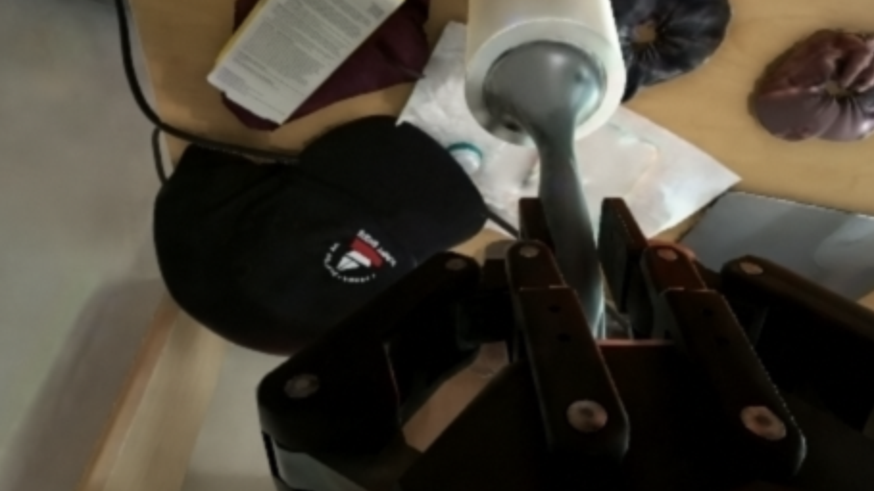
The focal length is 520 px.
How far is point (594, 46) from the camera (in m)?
0.196
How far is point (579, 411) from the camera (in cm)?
7.5
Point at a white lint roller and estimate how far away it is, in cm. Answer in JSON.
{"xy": [559, 66], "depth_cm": 19.9}
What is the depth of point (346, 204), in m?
0.397
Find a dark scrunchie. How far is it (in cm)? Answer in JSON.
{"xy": [700, 4], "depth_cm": 30.8}
